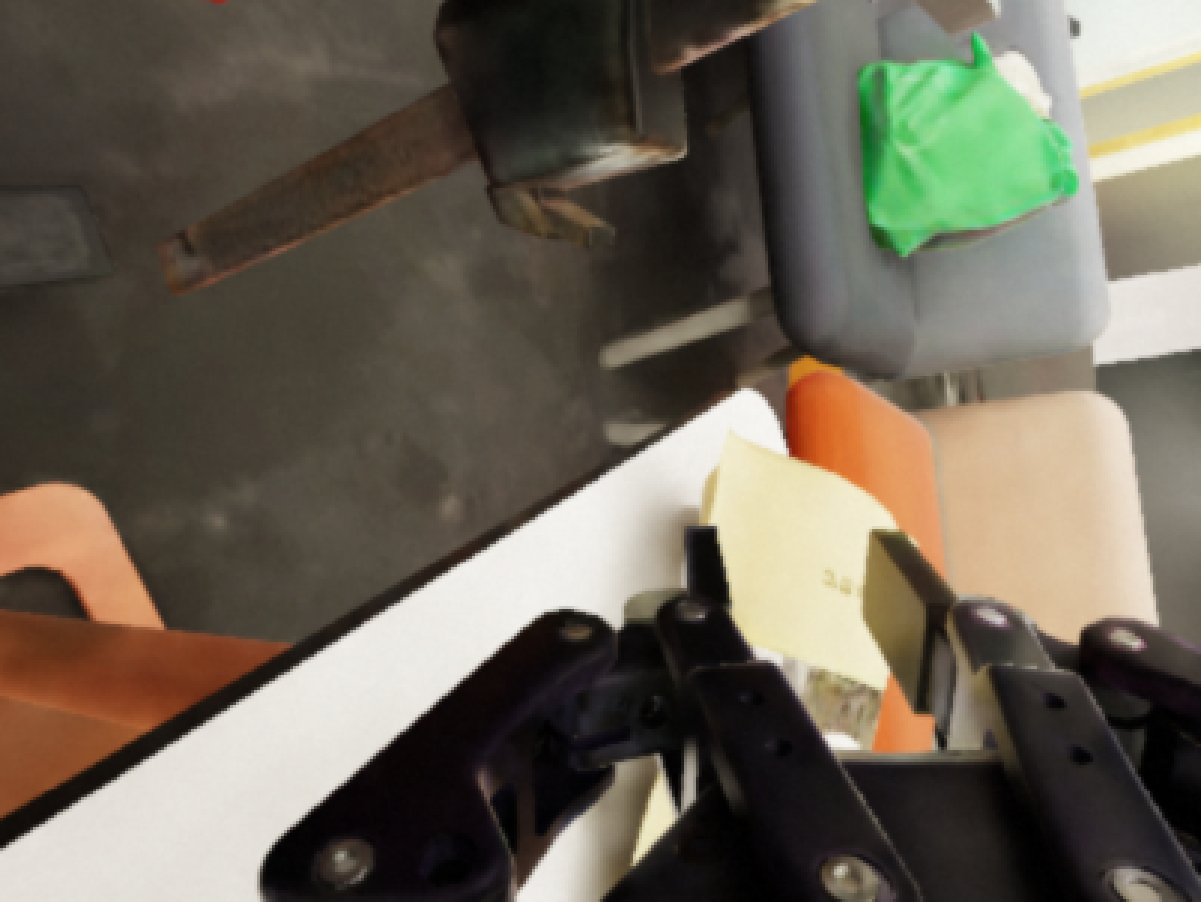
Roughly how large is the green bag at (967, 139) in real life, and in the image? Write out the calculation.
Physical size: about 34.5 cm
Edge pixels: (863, 170), (1048, 117)
Size in pixels = sqrt((1048 - 863)^2 + (170 - 117)^2) = 192 px
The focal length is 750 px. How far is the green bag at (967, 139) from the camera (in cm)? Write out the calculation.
Distance from the camera = focal length * physical size / size in pixels = 750 * 34.5 / 192 = 134.8 cm
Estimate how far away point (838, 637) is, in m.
0.228
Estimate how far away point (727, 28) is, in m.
0.123
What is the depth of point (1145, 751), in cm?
11.9
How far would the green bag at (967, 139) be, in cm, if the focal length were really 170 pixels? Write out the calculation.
Distance from the camera = focal length * physical size / size in pixels = 170 * 34.5 / 192 = 30.5 cm
